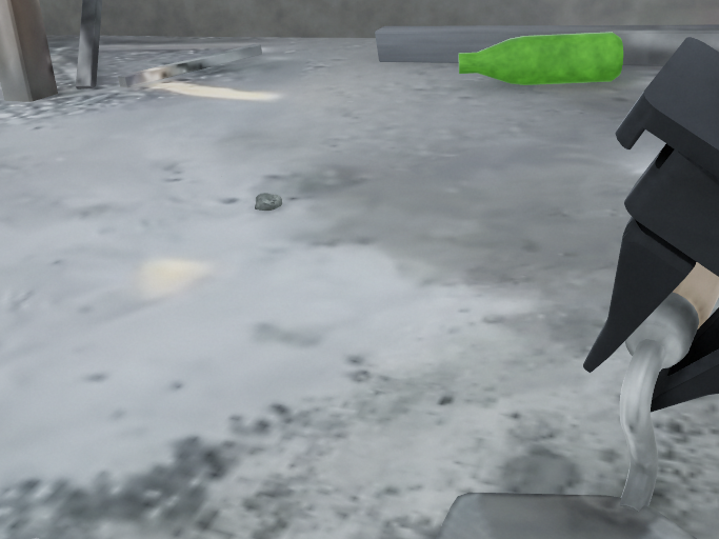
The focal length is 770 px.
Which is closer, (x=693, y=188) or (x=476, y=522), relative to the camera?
(x=693, y=188)

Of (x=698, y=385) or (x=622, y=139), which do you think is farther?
(x=698, y=385)

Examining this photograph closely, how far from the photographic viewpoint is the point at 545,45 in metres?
1.013

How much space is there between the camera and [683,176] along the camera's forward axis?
0.608ft

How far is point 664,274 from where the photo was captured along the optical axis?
0.202m

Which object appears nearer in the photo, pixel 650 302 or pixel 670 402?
pixel 650 302

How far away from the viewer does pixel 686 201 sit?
18.8 centimetres

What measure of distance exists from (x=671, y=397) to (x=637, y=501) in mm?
46

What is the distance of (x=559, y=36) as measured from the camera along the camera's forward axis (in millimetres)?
1020

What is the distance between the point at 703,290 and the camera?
0.256m

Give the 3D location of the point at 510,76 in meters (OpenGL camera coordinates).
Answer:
(0.206, 0.263, -1.032)

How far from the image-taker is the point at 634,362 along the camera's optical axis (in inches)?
9.57

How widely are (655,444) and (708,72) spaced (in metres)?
0.125

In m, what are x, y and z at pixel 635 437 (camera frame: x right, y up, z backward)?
(0.092, -0.056, -0.249)

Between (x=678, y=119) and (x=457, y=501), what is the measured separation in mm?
159

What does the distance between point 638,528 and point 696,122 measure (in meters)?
0.142

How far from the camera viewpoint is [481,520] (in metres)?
0.266

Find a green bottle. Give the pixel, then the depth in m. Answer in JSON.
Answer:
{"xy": [555, 54], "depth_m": 1.010}
